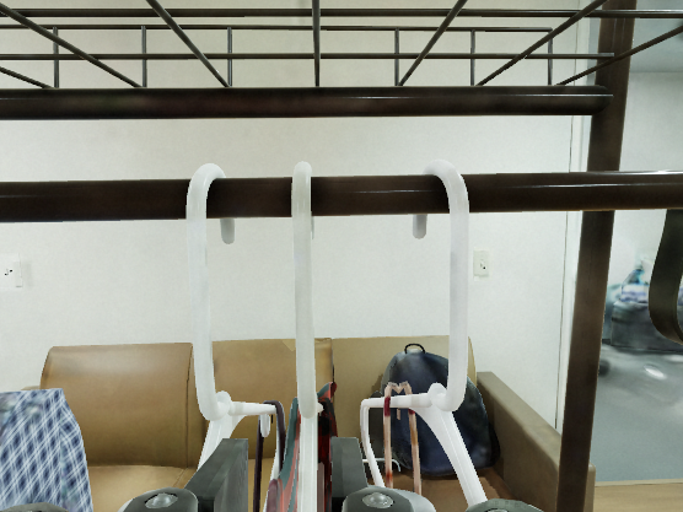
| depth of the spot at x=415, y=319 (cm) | 198.4 |
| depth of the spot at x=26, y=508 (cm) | 6.9 |
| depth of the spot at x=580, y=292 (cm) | 30.6 |
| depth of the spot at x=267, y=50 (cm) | 178.7 |
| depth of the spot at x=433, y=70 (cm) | 184.8 |
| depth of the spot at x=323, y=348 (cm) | 181.5 |
